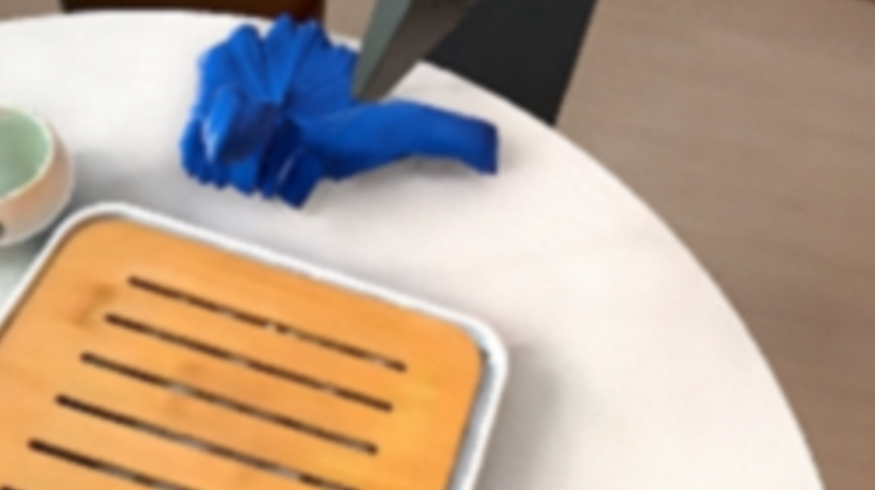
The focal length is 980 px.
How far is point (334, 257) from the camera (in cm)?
47.7
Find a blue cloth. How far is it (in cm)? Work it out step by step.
Location: (302, 92)
Endpoints: (196, 91), (496, 157)
Size in pixels = sqrt((496 - 196)**2 + (157 - 91)**2) = 307 px
Physical size ~ 15.7 cm
Depth = focal length * physical size / size in pixels = 980 * 15.7 / 307 = 50.1 cm
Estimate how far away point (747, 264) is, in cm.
146.0
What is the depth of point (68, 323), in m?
0.407
